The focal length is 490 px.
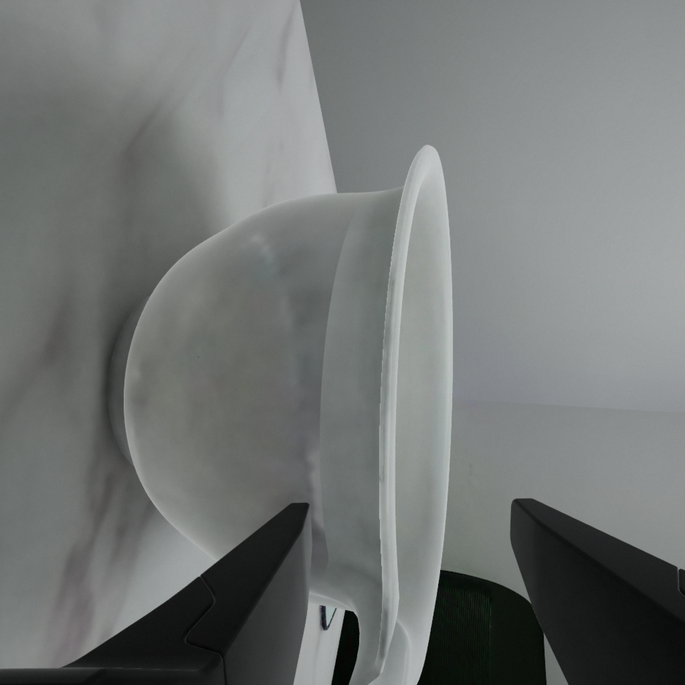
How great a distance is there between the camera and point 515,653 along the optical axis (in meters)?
1.192

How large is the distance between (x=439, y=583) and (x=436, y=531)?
1137 millimetres

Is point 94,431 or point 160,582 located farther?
point 160,582

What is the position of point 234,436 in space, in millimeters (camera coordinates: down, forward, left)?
(28, 145, 32)

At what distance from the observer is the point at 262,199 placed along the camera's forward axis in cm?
34.5

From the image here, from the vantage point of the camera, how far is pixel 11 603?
0.543 feet

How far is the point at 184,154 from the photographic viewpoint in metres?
0.254

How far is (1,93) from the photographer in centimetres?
15.6

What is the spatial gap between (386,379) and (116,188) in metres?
0.159

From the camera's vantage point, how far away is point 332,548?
0.473 ft

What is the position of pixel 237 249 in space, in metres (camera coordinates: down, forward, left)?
(-0.032, 0.167, 0.036)

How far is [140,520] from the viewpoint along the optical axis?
22.8 centimetres

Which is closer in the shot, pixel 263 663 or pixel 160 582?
pixel 263 663

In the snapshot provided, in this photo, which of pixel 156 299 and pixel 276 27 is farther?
pixel 276 27

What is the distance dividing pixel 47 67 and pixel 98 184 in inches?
1.64

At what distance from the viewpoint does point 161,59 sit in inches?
9.17

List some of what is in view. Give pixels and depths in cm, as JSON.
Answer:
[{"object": "white bowl", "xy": [339, 356], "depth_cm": 13.7}]

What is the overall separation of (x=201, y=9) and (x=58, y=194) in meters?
0.155
